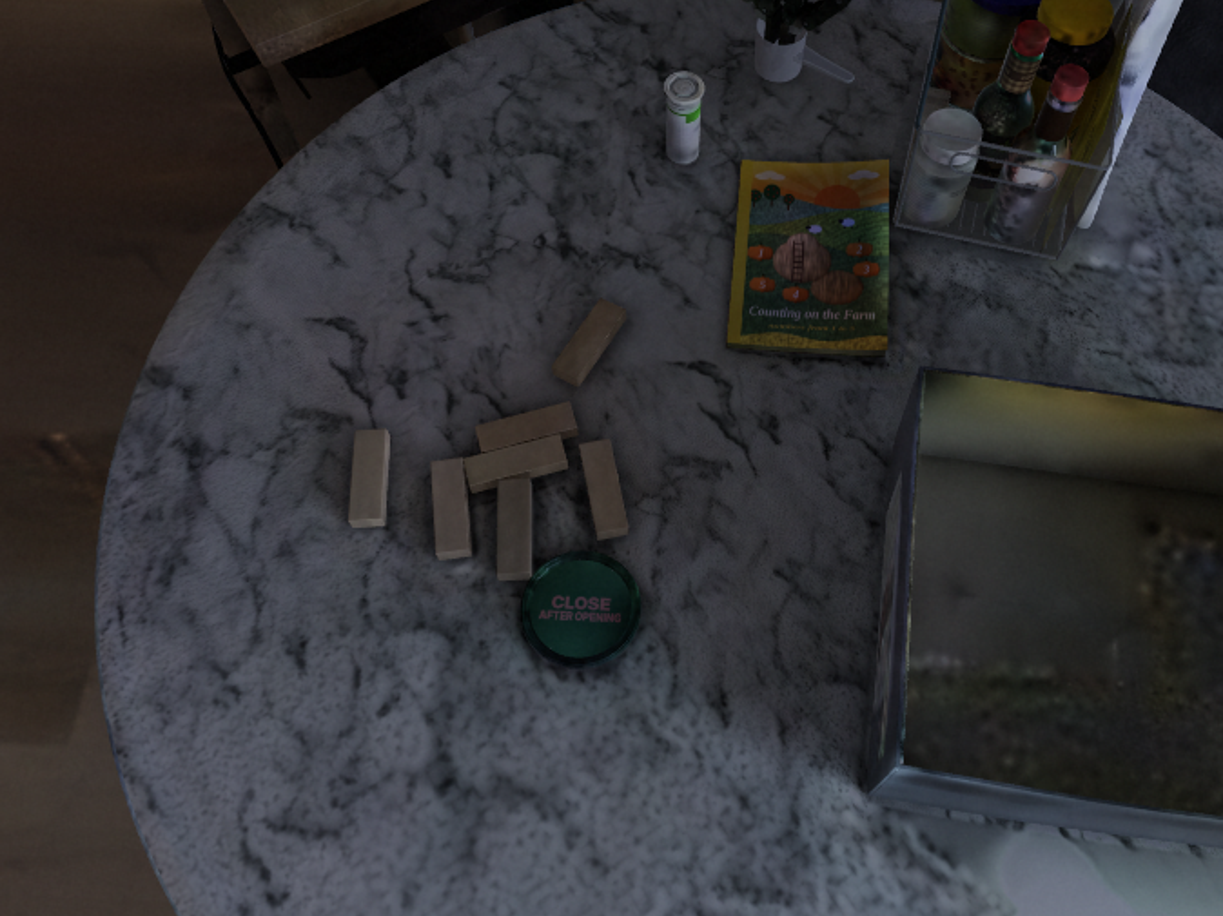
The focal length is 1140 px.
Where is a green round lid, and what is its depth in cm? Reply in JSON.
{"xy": [577, 597], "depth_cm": 82.0}
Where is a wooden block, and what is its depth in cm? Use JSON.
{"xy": [587, 349], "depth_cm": 90.6}
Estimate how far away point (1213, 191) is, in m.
1.012
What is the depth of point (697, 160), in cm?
101.7
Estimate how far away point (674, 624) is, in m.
0.817
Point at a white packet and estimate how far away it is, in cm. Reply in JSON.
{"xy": [1145, 26], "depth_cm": 80.5}
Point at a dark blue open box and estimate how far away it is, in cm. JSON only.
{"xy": [1153, 653], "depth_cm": 81.0}
